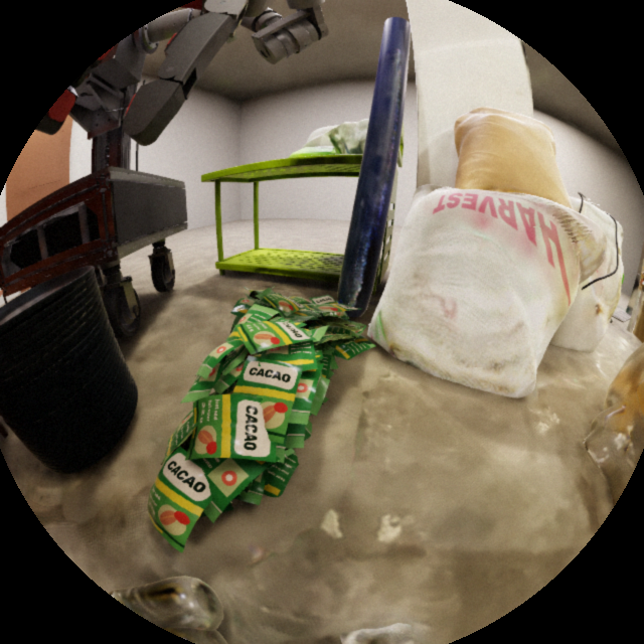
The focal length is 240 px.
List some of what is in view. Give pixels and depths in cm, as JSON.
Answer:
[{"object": "dark blue long roll", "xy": [368, 199], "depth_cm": 49.1}, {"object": "tan bag", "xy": [488, 132], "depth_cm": 25.4}, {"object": "white sack", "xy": [510, 301], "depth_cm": 28.8}, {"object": "black round tray", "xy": [57, 284], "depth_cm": 22.8}, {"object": "lime-green slotted rack", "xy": [256, 261], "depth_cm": 92.5}]

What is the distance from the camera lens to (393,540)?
16.6 cm

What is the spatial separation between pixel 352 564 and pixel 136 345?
1.989 ft

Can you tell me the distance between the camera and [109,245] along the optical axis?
0.307 metres

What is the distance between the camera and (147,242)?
0.445 meters

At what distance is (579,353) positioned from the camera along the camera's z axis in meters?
0.432

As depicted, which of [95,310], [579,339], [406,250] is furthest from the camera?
[579,339]

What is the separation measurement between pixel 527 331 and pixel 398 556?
0.372m

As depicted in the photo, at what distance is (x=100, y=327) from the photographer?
0.734 feet

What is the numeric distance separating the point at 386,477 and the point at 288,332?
220 millimetres

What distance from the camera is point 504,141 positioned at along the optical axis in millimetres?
237

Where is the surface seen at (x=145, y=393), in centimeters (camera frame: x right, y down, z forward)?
(-31.8, 12.9, 33.3)

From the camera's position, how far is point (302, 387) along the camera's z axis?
243 mm

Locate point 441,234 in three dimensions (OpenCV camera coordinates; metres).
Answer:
(0.181, -0.132, 0.314)

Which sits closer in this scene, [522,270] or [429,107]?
[522,270]

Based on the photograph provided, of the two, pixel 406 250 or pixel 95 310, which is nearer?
pixel 95 310

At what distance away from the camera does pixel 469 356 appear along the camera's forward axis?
350 mm

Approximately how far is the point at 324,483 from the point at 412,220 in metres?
0.417
